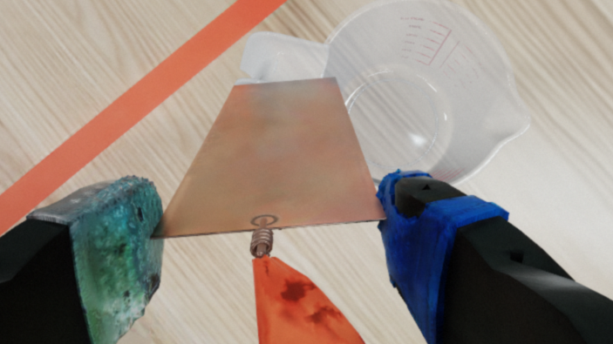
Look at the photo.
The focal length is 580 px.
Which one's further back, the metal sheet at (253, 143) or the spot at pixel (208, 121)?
the spot at pixel (208, 121)
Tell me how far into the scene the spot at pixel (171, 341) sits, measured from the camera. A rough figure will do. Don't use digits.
thirty-five centimetres
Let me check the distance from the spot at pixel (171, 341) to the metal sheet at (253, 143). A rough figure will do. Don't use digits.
twenty-three centimetres
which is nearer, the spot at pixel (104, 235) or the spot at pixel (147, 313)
the spot at pixel (104, 235)
